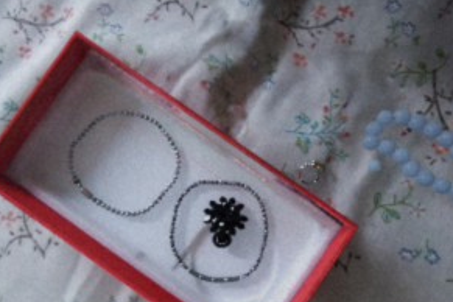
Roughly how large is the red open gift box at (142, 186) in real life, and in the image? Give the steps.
Actual size ≈ 18.5 cm
Edges: (23, 104), (308, 301)
Apparent size = √((308 - 23)² + (301 - 104)²) = 346 px
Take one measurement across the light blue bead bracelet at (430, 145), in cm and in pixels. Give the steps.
Actual size ≈ 3.8 cm
Edges: (411, 177), (442, 127)
Apparent size = √((442 - 411)² + (177 - 127)²) = 59 px
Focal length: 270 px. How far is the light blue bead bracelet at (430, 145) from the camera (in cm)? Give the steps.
Distance = focal length · actual size / apparent size = 270 · 3.8 / 59 = 17.4 cm
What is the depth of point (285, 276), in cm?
16.2
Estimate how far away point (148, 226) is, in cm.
16.2
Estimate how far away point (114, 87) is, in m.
0.164
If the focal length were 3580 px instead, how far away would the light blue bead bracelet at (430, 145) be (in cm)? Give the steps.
Distance = focal length · actual size / apparent size = 3580 · 3.8 / 59 = 230.6 cm
